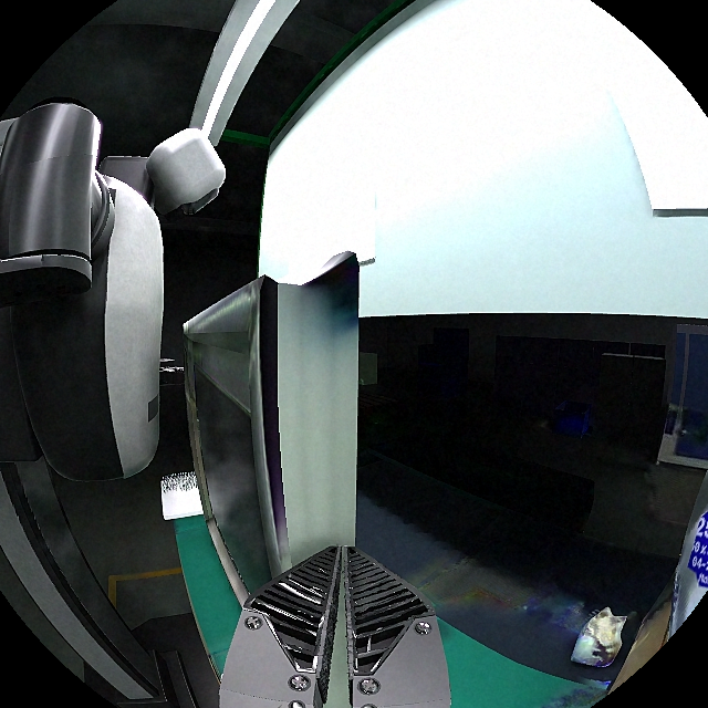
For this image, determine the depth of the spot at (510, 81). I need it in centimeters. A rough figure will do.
19 cm
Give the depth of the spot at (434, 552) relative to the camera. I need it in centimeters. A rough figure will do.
53 cm
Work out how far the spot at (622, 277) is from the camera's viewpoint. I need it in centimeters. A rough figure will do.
16 cm
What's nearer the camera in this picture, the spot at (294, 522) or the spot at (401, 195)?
The spot at (294, 522)
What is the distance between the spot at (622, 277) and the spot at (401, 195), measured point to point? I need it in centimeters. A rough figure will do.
28 cm
